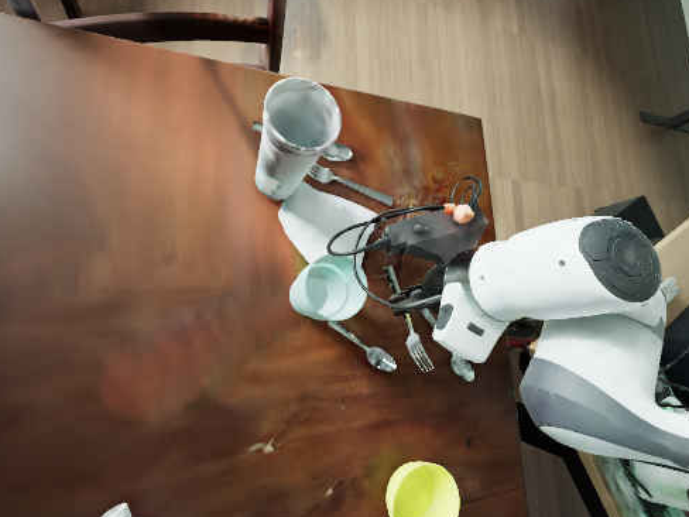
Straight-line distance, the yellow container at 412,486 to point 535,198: 1737 millimeters.
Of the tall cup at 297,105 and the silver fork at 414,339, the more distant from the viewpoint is the silver fork.
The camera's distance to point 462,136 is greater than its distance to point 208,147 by 193 millimeters.
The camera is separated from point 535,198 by 1882 millimeters.
